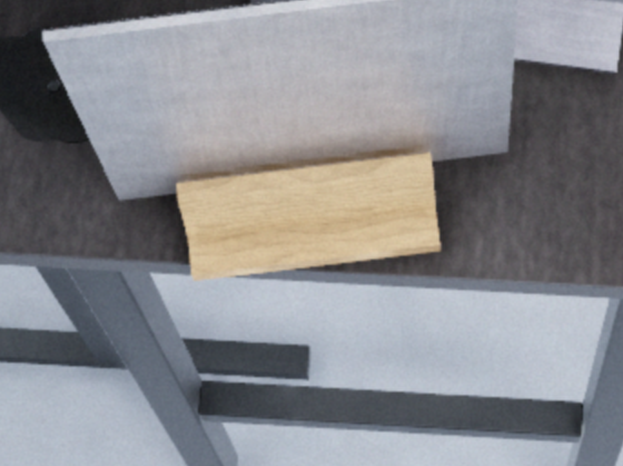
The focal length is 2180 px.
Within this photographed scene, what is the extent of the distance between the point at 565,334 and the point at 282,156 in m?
0.925

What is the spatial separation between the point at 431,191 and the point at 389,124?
0.047m

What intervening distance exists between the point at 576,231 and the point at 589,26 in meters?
0.094

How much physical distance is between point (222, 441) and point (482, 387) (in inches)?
9.70

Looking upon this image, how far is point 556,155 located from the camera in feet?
3.195

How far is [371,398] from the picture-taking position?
60.42 inches

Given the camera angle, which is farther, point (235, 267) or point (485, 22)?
point (235, 267)

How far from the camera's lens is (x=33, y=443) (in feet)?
5.997

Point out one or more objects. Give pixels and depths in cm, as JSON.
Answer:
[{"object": "plate", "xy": [358, 98], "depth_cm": 88.1}]

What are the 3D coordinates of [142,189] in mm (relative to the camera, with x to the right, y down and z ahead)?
(-74, -19, 958)

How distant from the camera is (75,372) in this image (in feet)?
6.048

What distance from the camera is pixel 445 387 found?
1820 millimetres

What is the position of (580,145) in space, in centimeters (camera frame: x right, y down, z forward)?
(12.1, -3.9, 97.4)

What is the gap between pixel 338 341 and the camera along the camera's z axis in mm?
1837

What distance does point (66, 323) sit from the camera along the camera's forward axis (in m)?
1.857

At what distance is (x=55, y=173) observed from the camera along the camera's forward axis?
98.6cm
